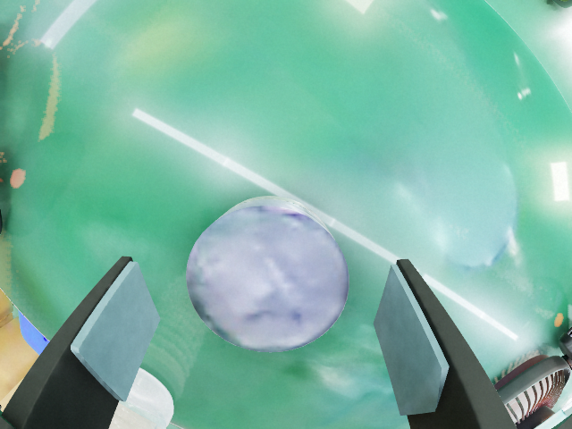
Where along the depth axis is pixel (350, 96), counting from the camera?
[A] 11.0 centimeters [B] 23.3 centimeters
[A]
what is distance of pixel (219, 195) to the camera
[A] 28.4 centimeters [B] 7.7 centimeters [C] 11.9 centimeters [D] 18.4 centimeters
[C]
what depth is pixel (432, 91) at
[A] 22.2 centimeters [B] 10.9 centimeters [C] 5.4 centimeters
[B]
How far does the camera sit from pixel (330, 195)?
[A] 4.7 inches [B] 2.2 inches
[A]
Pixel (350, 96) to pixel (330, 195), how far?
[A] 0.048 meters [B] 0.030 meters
[A]
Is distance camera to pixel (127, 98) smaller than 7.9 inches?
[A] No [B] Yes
[B]
